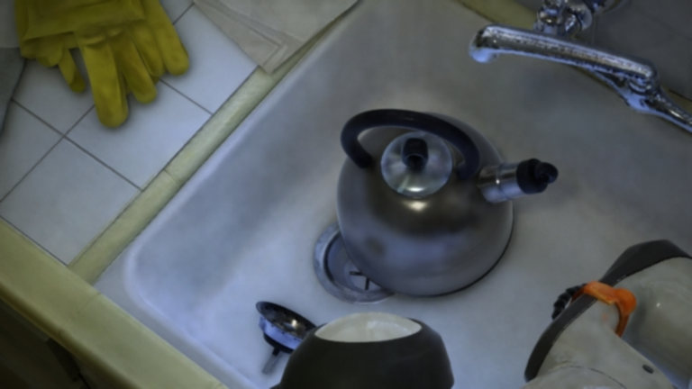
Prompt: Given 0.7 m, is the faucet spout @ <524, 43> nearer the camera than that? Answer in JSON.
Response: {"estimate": false}

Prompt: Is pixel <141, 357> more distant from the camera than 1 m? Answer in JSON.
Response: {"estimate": true}

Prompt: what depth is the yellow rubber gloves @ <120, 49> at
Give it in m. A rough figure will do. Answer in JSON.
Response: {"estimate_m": 1.5}

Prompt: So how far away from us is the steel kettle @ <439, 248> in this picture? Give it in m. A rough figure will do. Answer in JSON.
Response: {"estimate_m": 1.5}

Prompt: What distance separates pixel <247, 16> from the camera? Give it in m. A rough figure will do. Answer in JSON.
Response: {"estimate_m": 1.6}

